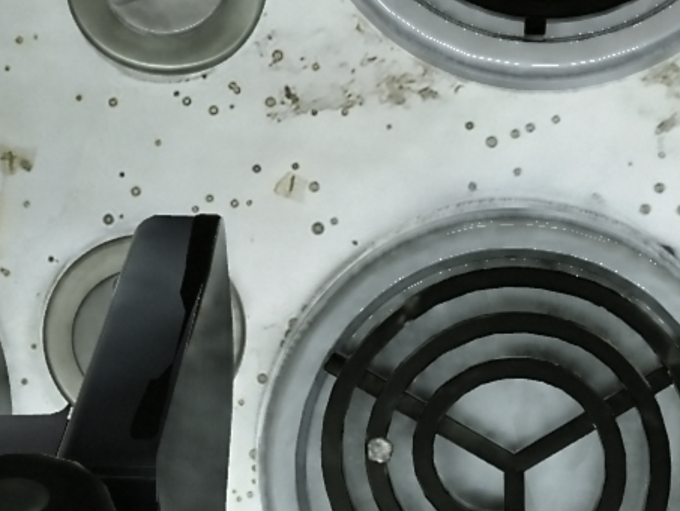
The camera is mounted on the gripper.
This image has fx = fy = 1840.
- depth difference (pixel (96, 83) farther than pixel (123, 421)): 387 mm
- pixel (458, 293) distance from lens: 475 mm
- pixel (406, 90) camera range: 496 mm
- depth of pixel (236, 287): 498 mm
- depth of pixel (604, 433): 472 mm
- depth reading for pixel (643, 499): 479 mm
